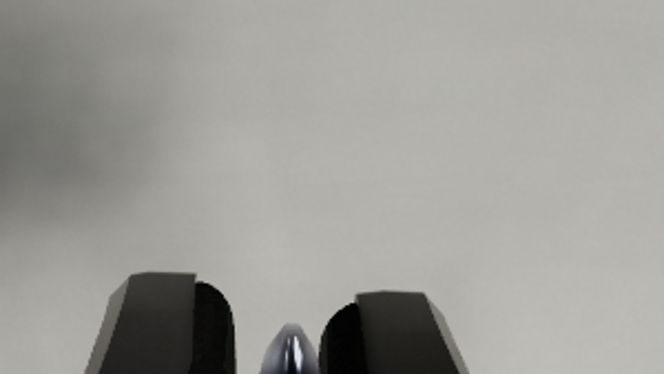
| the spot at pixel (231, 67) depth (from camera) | 95 millimetres |
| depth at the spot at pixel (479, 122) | 100 millimetres |
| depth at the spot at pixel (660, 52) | 96 millimetres |
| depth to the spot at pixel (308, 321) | 114 millimetres |
